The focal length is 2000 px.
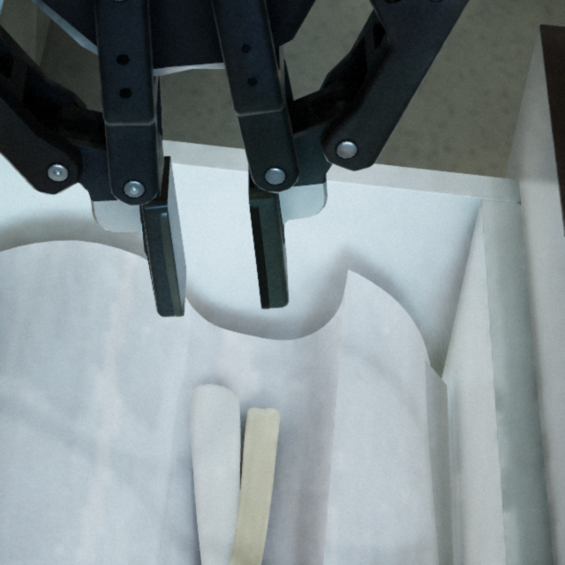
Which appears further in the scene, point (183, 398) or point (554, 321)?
point (183, 398)

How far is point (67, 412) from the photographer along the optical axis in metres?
0.612

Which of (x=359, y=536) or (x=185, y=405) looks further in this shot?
(x=185, y=405)

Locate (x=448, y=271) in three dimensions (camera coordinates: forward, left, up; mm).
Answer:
(710, -59, 4)

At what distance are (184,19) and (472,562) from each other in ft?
0.756

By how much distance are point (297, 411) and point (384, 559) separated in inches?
3.59

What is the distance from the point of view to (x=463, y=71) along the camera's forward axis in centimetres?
187.4

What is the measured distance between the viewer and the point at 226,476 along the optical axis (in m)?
0.639

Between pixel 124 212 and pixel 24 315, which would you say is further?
pixel 24 315

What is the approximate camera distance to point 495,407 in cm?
60.8

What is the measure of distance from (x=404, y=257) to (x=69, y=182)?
241mm

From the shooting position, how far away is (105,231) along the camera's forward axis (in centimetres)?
70.4

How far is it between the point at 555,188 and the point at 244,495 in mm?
137

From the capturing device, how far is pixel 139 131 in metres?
0.476

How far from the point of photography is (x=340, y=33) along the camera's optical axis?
190.0 cm

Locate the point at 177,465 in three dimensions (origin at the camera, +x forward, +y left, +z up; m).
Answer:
(0.641, 0.033, -0.059)

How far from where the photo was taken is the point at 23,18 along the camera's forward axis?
1.314 metres

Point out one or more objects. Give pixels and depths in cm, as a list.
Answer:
- white utensil (216, 454): 64.6 cm
- pale yellow plastic knife (261, 425): 66.5 cm
